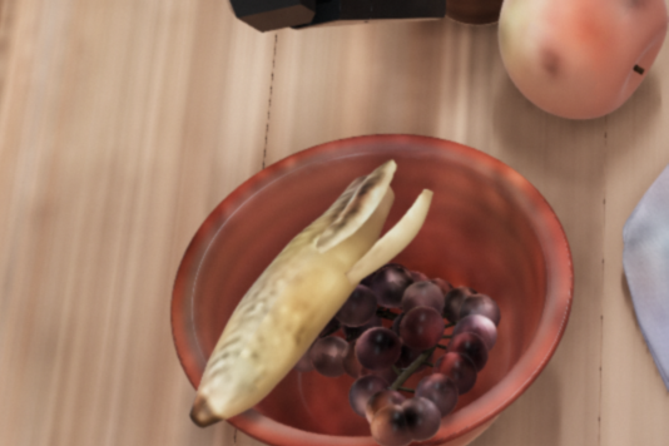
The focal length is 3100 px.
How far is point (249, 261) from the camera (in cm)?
131.2
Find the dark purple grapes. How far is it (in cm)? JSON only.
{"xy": [376, 347], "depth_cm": 122.6}
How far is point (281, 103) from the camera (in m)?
1.425
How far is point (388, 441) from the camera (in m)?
1.202
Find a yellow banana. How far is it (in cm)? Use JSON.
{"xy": [248, 335], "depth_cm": 122.8}
